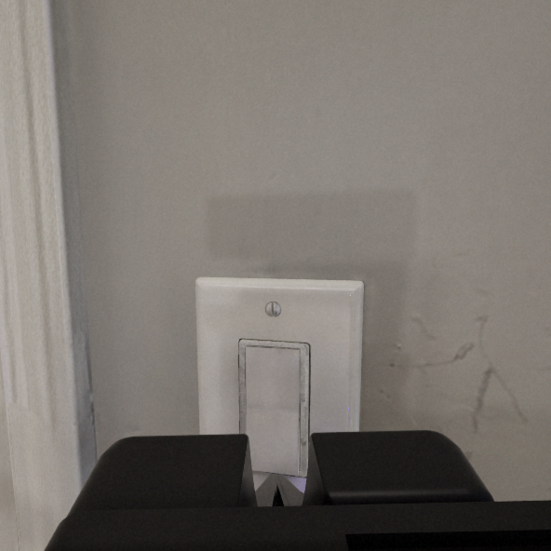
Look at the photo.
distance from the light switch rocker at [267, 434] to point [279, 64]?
Roughly 6.7 inches in a straight line.

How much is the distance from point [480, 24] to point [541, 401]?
~6.1 inches

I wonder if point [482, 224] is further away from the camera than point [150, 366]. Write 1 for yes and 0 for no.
0

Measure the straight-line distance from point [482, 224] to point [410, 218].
approx 1.1 inches

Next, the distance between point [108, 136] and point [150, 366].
That's roughly 4.8 inches.

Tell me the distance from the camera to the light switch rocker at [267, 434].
6.3 inches from the camera.

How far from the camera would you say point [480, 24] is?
5.4 inches, roughly.

